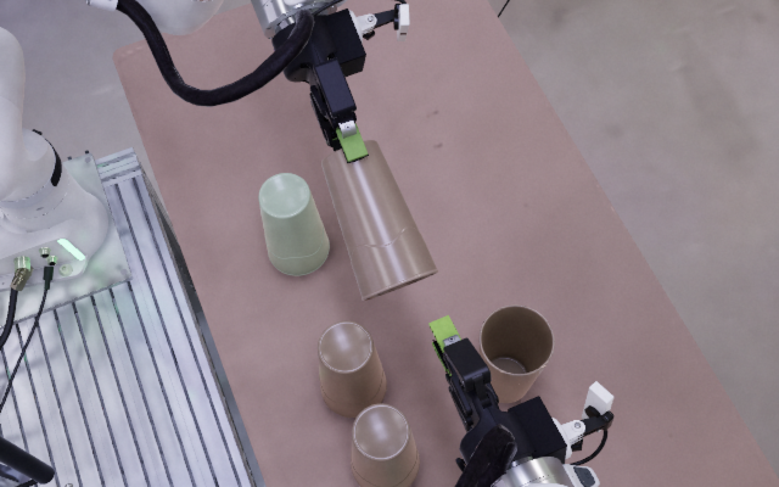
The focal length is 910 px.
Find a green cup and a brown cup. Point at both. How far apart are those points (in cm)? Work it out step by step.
Green cup: pixel (285, 195), depth: about 116.8 cm
Brown cup: pixel (375, 231), depth: about 96.0 cm
Gap across the image: about 12.9 cm
Depth gap = 116.8 - 96.0 = 20.8 cm
Distance = sqrt(gap across the image^2 + depth gap^2) = sqrt(12.9^2 + 20.8^2) = 24.5 cm
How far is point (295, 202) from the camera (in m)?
1.163
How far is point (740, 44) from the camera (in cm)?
253.5
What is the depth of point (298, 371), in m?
1.233
